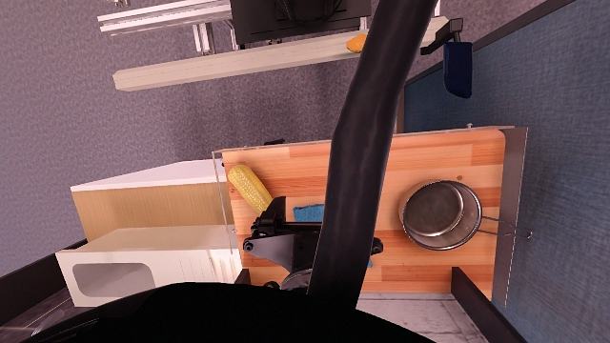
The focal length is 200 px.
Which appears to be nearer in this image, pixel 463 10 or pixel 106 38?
pixel 463 10

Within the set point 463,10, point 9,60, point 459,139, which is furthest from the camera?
point 9,60

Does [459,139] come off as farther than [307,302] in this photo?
Yes

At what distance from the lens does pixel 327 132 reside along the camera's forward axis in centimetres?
80.6

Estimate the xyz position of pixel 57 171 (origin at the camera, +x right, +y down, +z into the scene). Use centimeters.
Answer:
(-120.9, 0.2, 97.5)

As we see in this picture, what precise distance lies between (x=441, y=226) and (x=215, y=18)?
437 millimetres

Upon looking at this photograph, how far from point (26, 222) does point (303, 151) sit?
66.71 inches

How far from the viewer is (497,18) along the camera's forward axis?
0.672 meters

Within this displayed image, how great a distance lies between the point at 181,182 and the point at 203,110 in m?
0.499

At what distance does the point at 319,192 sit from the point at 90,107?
46.59 inches

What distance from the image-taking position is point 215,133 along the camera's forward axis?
854 millimetres

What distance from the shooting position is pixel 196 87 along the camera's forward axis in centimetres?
82.1

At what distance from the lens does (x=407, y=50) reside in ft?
0.064

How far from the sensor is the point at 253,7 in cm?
25.1

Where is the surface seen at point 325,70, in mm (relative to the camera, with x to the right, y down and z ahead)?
(78, -383, 759)

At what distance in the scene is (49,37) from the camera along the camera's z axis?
0.841m

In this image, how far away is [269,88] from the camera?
793 mm
